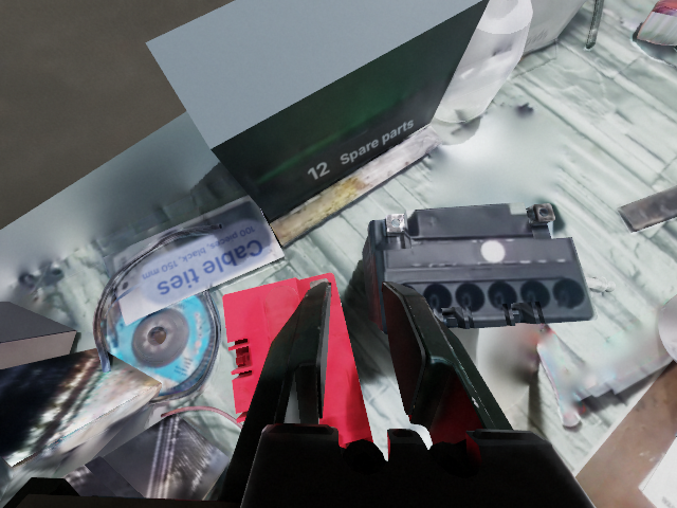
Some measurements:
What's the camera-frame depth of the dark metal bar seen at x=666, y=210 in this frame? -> 23 centimetres
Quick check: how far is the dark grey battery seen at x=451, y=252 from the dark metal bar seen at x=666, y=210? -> 29 centimetres
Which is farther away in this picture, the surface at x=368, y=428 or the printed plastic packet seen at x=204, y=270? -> The printed plastic packet seen at x=204, y=270
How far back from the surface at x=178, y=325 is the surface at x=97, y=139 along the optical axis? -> 55 centimetres
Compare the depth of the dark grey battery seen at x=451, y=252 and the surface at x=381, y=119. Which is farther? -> The surface at x=381, y=119
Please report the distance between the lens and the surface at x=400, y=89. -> 18 centimetres
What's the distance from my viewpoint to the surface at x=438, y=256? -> 13 centimetres
